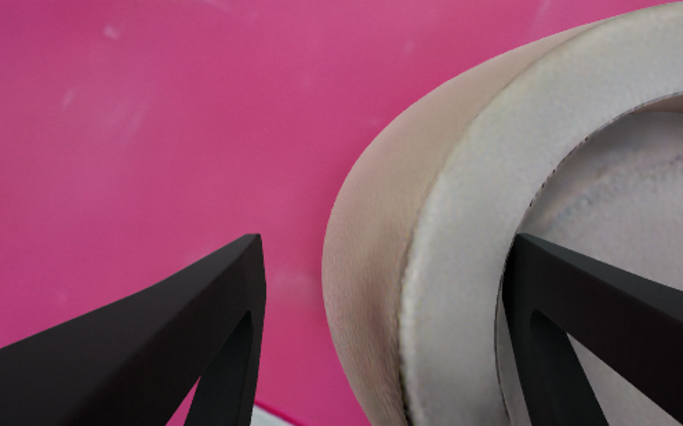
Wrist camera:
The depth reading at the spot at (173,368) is 5.0 centimetres.
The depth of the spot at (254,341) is 8.5 centimetres.
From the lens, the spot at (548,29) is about 22.6 centimetres away.
